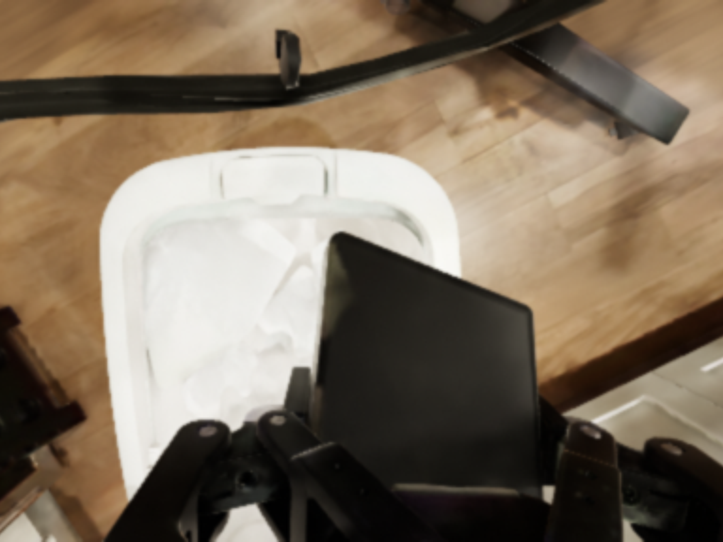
Depth comparison between the surface at (514, 294) and the surface at (353, 430): which is farther? Tell me briefly.
Answer:
I think the surface at (514, 294).
closest to cam between the surface at (580, 136) and the surface at (140, 494)? Tell me briefly.
Answer:
It looks like the surface at (140, 494) is nearer.
Looking at this photo, what's the depth of the surface at (281, 302) (millimeters)? Tell me briefly.
Answer:
Somewhere near 558 mm.
What's the distance from my viewpoint to the surface at (230, 279) (millimeters)? Tell me briefly.
Answer:
413 mm from the camera.
How far does the surface at (95, 55) lie from the point of view of this shot (millimeters)? Tell me briefly.
Answer:
About 821 mm.
